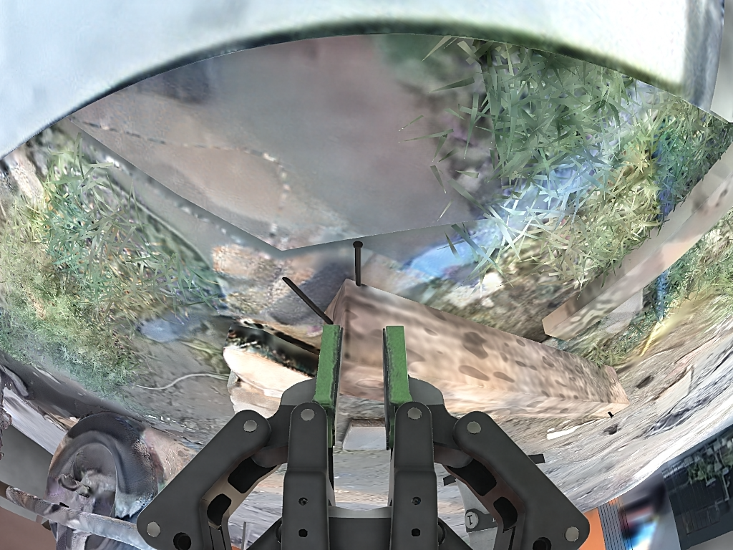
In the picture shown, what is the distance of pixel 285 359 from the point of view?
0.724ft

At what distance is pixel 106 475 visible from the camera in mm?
339

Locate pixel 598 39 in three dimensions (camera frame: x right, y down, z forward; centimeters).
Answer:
(5.6, -5.7, 4.6)

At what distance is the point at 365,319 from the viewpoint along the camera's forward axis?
6.78 inches

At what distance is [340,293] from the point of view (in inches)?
7.53

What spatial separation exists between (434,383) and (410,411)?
0.269 feet

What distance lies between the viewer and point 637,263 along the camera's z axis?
0.489ft

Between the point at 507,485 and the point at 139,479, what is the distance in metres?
0.544

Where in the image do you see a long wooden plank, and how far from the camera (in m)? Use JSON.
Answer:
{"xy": [686, 225], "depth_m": 0.118}

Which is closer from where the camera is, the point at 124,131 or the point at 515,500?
the point at 515,500

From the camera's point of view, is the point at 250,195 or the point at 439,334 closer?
the point at 250,195

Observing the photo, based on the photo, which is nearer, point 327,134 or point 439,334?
point 327,134

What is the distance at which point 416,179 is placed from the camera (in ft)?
0.427

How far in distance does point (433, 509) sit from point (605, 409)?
0.326 meters

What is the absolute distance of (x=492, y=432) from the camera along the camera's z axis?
3.33 inches

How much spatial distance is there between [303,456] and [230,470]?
24 mm

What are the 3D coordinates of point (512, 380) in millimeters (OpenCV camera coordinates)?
(102, 74, 197)

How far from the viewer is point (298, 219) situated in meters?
0.150
